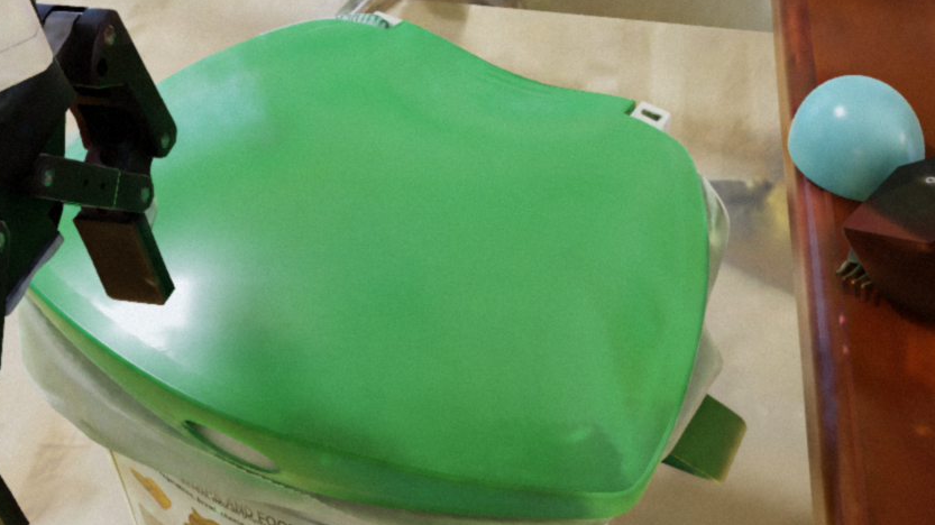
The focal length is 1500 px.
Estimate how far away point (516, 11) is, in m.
1.113
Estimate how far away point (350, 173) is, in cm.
58.4
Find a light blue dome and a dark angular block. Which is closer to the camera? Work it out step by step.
Light blue dome: pixel (876, 140), depth ≈ 72.6 cm
Dark angular block: pixel (931, 218), depth ≈ 65.3 cm
Compare the depths: 65.3 < 72.6
Answer: dark angular block
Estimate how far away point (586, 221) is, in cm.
58.0
